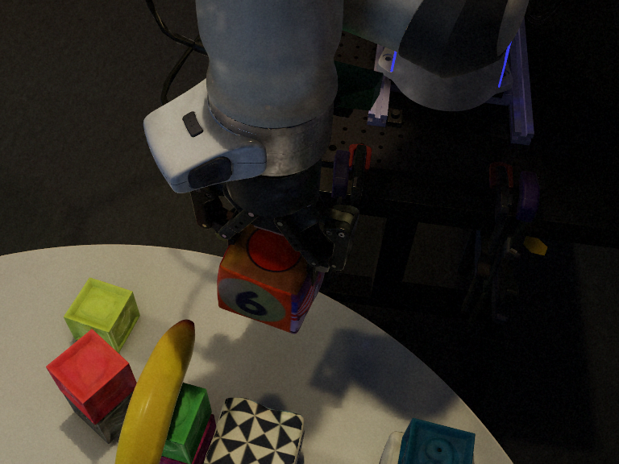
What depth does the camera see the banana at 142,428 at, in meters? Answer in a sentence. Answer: It's 0.551 m away.
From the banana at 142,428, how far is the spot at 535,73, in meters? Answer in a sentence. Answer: That's roughly 0.782 m.
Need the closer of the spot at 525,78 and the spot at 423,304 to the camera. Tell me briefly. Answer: The spot at 525,78.
